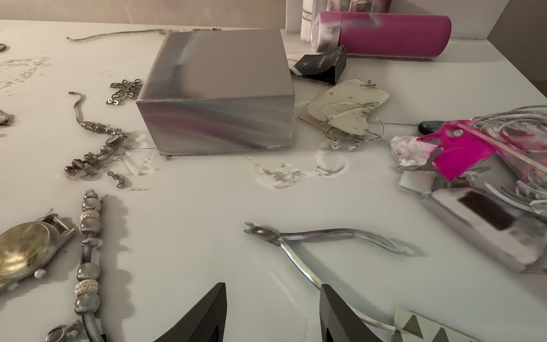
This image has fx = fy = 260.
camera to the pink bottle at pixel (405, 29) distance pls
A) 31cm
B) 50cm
A) 31cm
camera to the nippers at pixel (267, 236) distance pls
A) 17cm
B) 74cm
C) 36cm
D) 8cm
A) 17cm
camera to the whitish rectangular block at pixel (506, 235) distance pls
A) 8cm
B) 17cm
B) 17cm
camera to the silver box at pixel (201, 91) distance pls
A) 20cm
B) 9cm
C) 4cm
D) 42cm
A) 20cm
